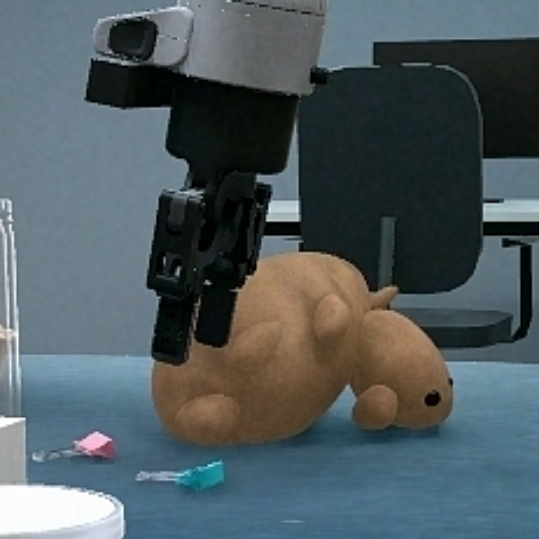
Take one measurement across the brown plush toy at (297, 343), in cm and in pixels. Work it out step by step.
Actual span ~ 12.8 cm
Edges: (289, 252), (305, 429)
Apparent span = sqrt((305 - 289)**2 + (429 - 252)**2) = 178 px
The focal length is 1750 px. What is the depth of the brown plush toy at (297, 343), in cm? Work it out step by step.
Distance from the camera = focal length * actual span / apparent span = 1750 * 12.8 / 178 = 125.8 cm
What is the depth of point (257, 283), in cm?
123.6
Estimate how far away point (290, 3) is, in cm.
99.0
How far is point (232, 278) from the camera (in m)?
1.107
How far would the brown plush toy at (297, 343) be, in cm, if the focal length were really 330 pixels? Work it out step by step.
Distance from the camera = focal length * actual span / apparent span = 330 * 12.8 / 178 = 23.7 cm
